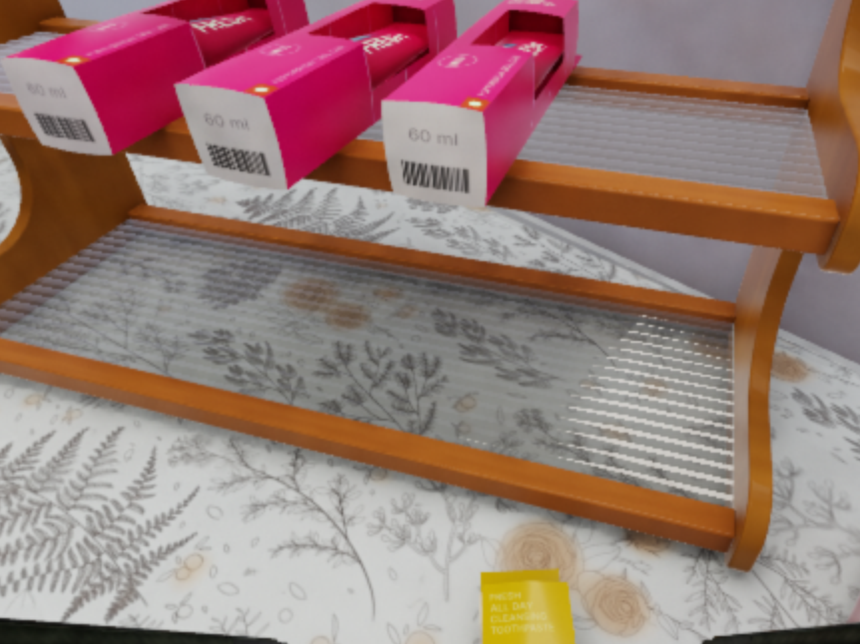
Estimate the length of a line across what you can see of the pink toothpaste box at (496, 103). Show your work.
Physical size ≈ 5.1 cm
Opposite edges: (431, 61), (534, 128)
Size in the image = sqrt((534 - 431)^2 + (128 - 61)^2) = 123 px
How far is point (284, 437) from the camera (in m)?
0.32
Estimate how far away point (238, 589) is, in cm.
27.4
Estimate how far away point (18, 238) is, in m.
0.40
